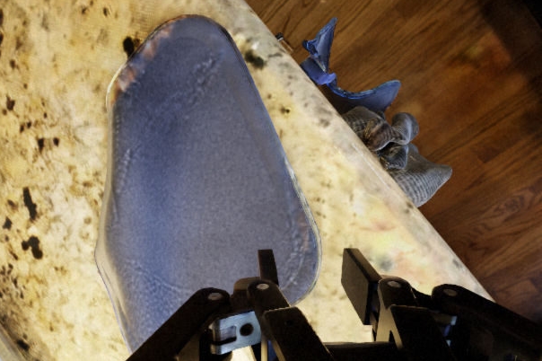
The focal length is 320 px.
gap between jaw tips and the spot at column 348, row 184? about 5.4 cm
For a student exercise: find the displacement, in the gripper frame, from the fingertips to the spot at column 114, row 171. 12.9 cm to the left, 3.6 cm up and 8.3 cm forward
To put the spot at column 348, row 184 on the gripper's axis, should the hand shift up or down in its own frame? up
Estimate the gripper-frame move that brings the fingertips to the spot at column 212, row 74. 5.3 cm to the left, 10.0 cm up and 6.3 cm forward
